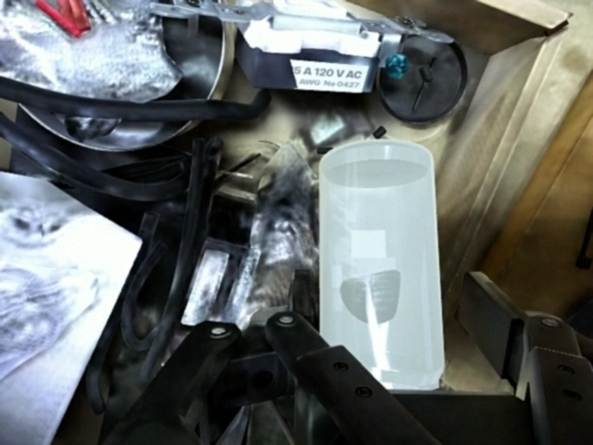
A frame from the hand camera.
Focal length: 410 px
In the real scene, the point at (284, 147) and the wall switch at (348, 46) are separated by 5 cm, point to point.
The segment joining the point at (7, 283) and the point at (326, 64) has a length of 14 cm.
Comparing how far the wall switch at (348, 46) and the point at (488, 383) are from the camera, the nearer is the wall switch at (348, 46).
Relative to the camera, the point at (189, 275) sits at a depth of 17 cm.
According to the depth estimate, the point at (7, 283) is 15 cm from the camera.
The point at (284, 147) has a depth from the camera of 17 cm.
